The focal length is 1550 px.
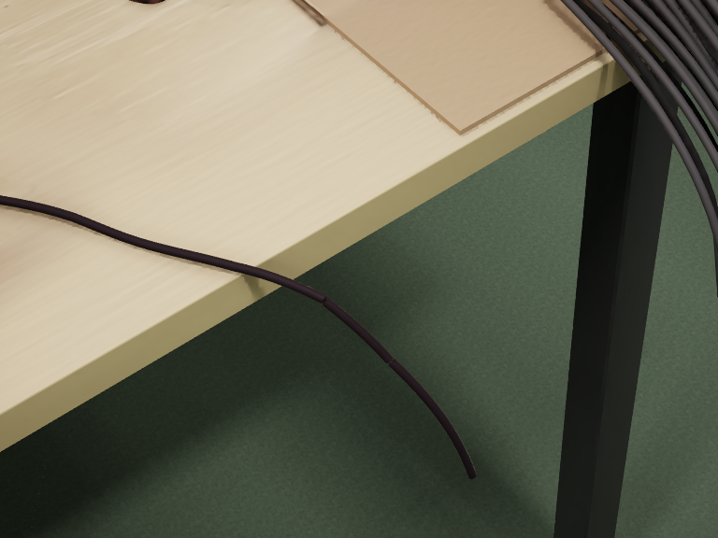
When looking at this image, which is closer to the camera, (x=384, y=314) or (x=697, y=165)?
(x=697, y=165)

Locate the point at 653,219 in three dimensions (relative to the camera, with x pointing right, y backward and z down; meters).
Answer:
(0.203, -1.065, -0.034)

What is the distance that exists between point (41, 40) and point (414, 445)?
31.53 inches

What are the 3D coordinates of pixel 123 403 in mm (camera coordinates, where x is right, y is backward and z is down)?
(-246, -1621, 140)

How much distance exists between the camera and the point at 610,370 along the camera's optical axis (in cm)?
116.9

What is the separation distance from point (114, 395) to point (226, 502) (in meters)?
0.18

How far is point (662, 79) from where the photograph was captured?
805 millimetres

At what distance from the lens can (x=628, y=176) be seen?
39.77 inches

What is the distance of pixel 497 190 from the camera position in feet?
5.90

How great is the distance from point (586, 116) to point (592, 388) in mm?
738

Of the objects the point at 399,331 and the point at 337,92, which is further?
the point at 399,331

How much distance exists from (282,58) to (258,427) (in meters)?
0.80

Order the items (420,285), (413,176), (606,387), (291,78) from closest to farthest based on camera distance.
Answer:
1. (413,176)
2. (291,78)
3. (606,387)
4. (420,285)

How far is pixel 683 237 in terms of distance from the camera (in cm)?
173.7

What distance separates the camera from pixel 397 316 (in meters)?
1.68

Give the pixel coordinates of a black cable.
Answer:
[458,443]

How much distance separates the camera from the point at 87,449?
5.196ft

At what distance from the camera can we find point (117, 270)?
75.1 cm
